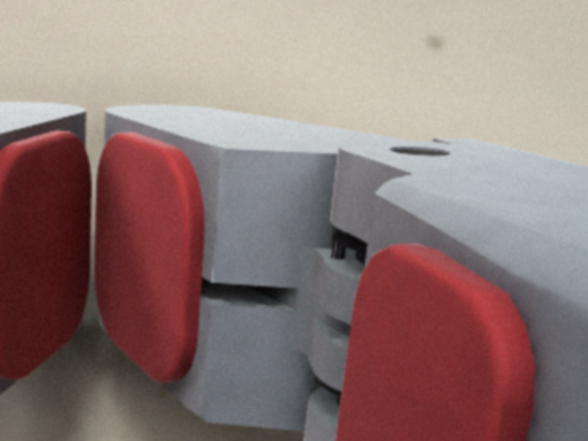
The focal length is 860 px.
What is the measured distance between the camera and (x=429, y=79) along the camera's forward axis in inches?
7.50

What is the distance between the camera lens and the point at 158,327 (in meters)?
0.109

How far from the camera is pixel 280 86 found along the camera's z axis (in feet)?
0.596

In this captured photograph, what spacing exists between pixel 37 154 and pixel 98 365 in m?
0.051

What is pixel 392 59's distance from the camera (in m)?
0.191

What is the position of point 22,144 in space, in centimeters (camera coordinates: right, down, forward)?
(-3.3, -1.0, 10.3)

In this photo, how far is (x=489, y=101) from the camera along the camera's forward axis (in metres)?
0.191

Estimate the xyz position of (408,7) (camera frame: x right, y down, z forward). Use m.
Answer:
(0.022, -0.044, 0.199)

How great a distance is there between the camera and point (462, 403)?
5.8 centimetres

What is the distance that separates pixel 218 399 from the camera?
106 mm

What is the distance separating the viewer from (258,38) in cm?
18.6

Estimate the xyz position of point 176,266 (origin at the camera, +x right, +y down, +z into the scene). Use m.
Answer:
(-0.014, 0.005, 0.104)

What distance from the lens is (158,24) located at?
182 mm
